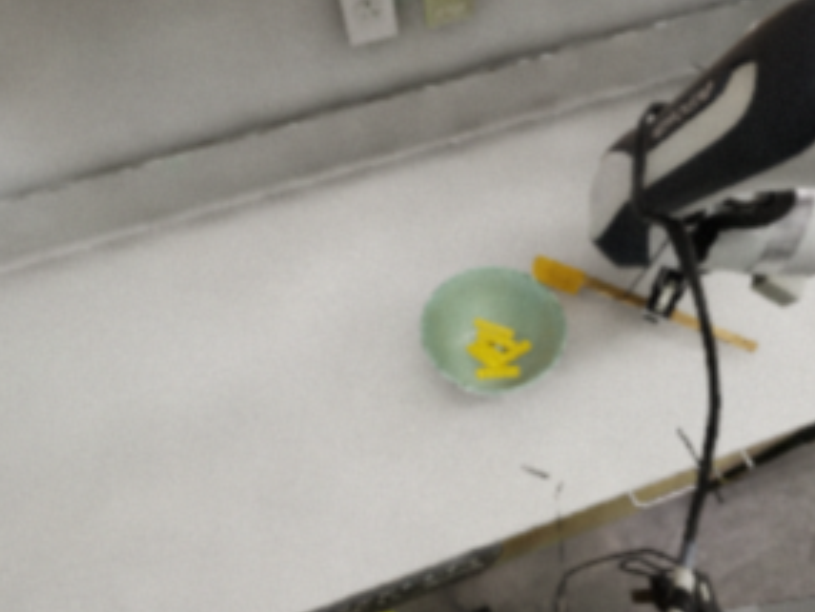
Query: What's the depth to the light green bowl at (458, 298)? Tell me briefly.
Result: It's roughly 635 millimetres from the lens.
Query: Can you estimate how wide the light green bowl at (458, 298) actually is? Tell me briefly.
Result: Around 168 millimetres across.
